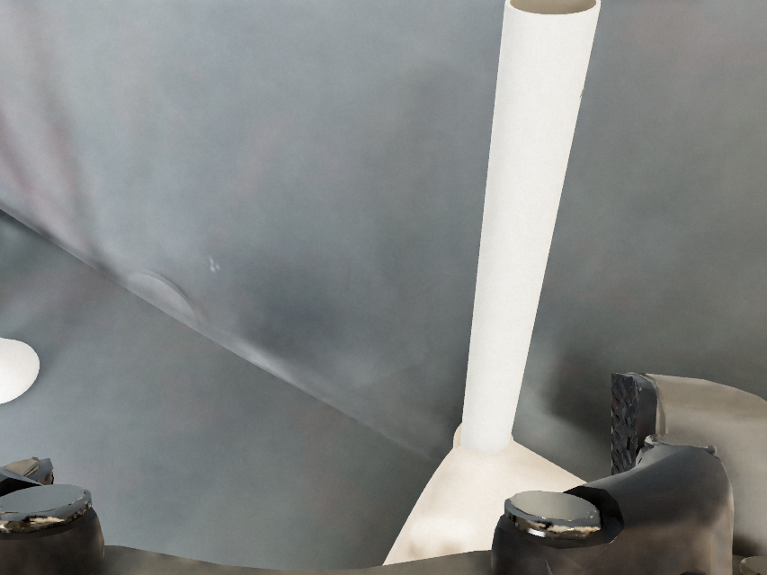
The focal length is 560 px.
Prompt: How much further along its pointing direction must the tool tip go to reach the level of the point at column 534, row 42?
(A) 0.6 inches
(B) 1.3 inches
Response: (B) 1.3 inches

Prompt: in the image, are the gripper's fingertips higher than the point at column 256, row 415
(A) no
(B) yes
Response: (A) no

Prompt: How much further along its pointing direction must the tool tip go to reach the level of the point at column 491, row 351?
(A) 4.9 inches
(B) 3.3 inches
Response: (A) 4.9 inches

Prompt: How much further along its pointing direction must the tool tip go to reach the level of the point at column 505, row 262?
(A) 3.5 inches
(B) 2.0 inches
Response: (A) 3.5 inches

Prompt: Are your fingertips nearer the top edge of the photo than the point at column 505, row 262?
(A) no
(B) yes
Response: (A) no

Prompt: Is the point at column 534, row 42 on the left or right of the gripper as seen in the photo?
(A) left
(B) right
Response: (B) right

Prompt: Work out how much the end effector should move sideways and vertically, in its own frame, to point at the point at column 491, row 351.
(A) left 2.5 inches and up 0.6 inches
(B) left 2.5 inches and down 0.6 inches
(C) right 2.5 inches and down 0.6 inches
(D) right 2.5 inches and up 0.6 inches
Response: (D) right 2.5 inches and up 0.6 inches

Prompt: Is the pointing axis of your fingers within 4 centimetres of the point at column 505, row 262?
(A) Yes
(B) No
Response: (B) No

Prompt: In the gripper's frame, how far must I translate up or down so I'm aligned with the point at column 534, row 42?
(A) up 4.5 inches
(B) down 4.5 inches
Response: (A) up 4.5 inches

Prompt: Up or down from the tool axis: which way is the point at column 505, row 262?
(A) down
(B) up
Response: (B) up

